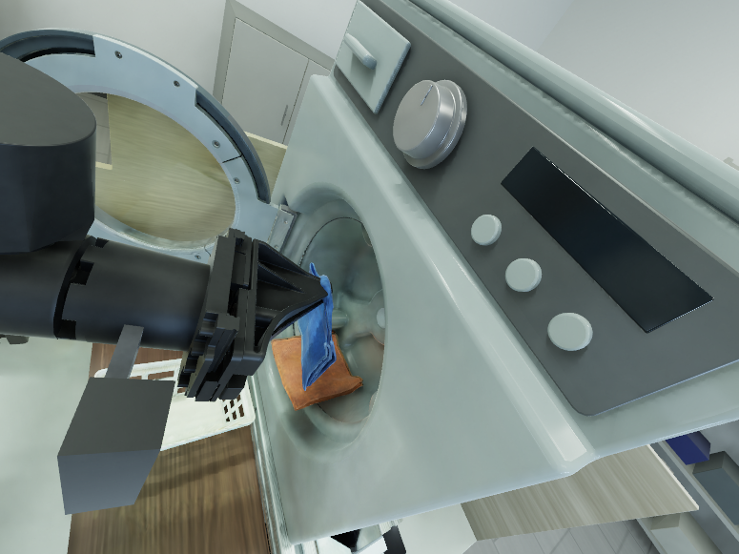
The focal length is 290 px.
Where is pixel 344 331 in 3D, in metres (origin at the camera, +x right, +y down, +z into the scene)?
(-0.036, 0.085, 0.435)

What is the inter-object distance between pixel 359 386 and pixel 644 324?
329 millimetres

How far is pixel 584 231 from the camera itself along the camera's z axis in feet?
0.381

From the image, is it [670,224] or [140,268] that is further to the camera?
[140,268]

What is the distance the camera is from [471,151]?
0.538 ft

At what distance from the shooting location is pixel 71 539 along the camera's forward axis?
268mm

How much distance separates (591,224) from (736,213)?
0.037m

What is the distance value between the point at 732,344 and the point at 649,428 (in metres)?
0.039

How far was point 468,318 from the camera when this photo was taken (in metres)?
0.143

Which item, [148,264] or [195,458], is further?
[195,458]

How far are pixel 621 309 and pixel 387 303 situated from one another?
121 mm

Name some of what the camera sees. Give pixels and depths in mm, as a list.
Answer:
- blue cloth [320,324]: 296 mm
- washing machine soap drawer [371,50]: 241 mm
- washing machine dial [415,130]: 175 mm

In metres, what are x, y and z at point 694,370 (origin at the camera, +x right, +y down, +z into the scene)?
(0.107, 0.031, 0.088)

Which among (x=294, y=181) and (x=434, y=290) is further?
(x=294, y=181)

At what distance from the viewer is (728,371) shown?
3.33 inches

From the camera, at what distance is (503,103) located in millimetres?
150

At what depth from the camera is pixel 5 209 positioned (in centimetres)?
10.4

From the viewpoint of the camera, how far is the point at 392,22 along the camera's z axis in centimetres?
22.9
